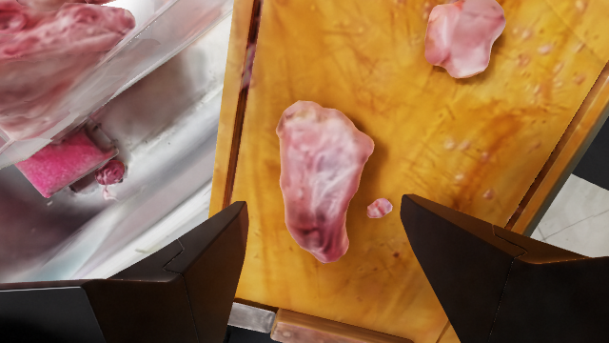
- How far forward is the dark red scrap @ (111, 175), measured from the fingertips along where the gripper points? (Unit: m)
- 0.196 m
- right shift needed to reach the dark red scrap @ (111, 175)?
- no
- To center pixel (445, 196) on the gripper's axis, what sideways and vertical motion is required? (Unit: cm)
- right 6.9 cm; down 1.4 cm
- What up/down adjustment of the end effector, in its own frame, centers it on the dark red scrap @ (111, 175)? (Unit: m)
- down 0.065 m
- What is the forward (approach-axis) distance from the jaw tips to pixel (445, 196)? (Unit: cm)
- 3.6 cm
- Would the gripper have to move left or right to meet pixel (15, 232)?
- left
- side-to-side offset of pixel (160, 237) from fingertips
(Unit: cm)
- left 10.2 cm
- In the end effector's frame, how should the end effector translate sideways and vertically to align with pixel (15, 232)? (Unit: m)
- left 0.281 m; down 0.102 m
